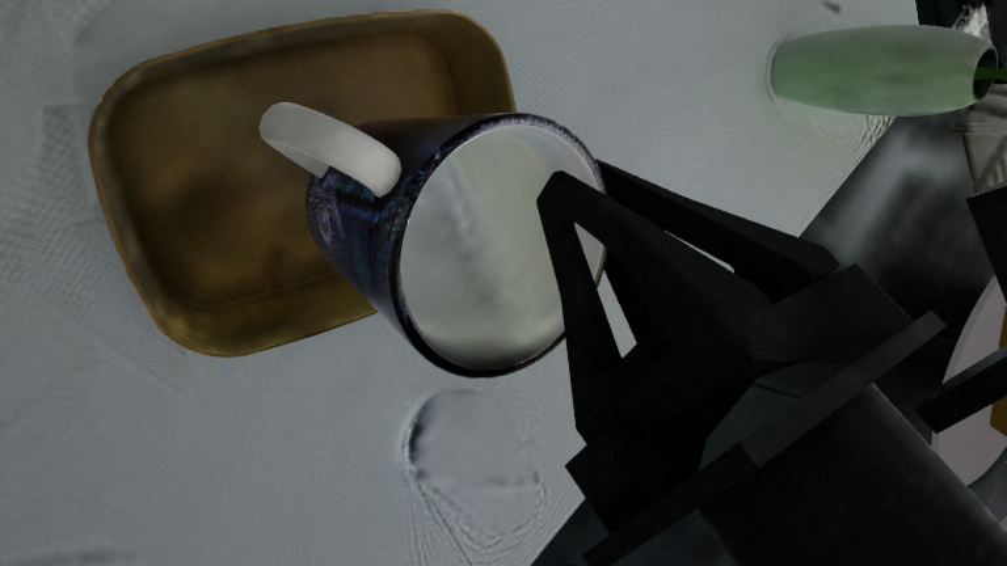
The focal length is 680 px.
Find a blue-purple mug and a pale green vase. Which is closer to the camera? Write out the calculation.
Blue-purple mug: pixel (418, 207), depth ≈ 26.9 cm
Pale green vase: pixel (825, 80), depth ≈ 43.7 cm
Compare the depths: 26.9 < 43.7
Answer: blue-purple mug
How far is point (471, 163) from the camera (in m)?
0.249
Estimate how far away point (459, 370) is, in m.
0.196
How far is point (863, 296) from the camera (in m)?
0.186
